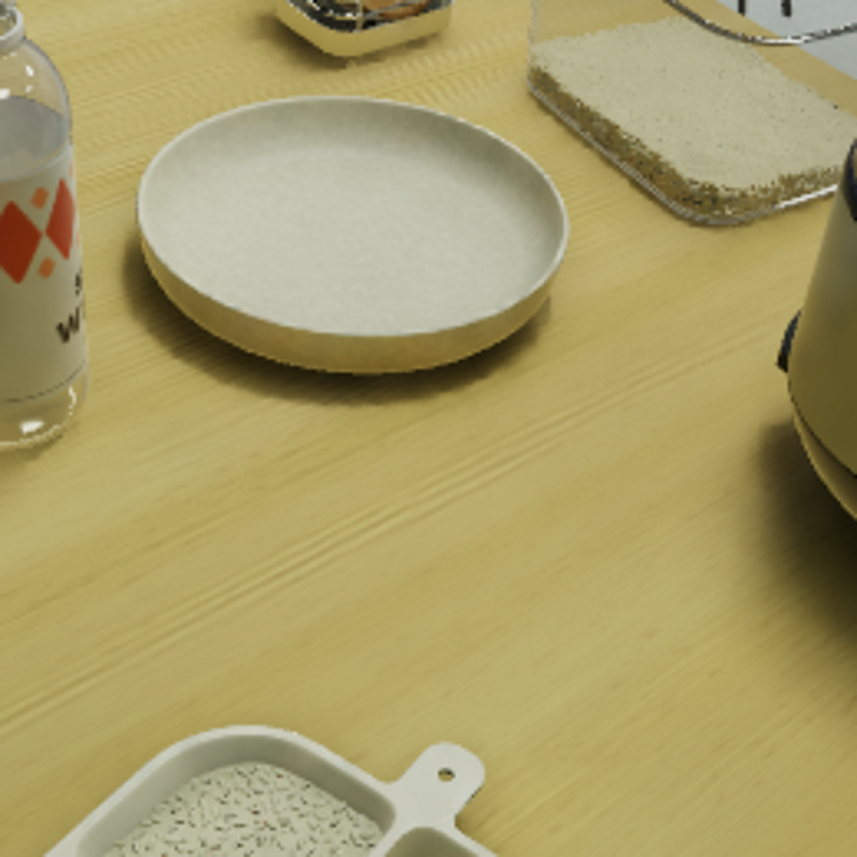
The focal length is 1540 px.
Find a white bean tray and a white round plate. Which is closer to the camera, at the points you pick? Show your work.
White bean tray: pixel (413, 838), depth: about 50.1 cm
White round plate: pixel (374, 265), depth: about 76.3 cm
Depths: 50.1 < 76.3
Closer: white bean tray
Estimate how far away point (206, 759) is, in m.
0.515
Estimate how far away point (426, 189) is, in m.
0.823
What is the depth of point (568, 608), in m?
0.616
